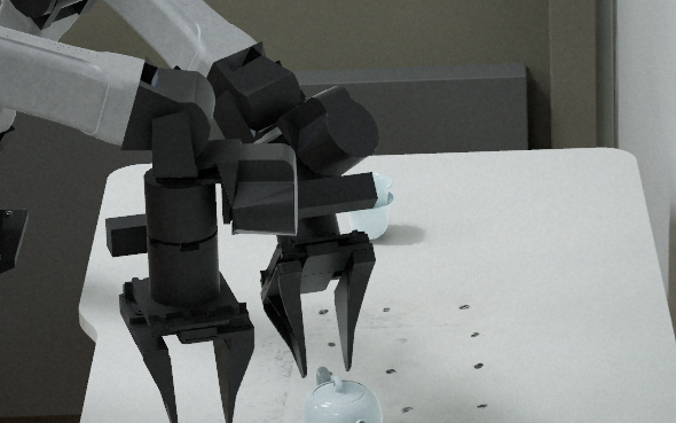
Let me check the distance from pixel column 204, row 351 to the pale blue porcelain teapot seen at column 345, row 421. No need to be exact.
0.3m
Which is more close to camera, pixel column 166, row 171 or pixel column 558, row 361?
pixel column 166, row 171
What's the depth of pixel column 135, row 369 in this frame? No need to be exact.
2.8m
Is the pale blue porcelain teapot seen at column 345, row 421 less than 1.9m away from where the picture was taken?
no
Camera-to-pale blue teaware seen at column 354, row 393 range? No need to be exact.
2.6m
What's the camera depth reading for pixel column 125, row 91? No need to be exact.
2.3m
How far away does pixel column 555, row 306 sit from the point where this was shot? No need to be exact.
2.9m
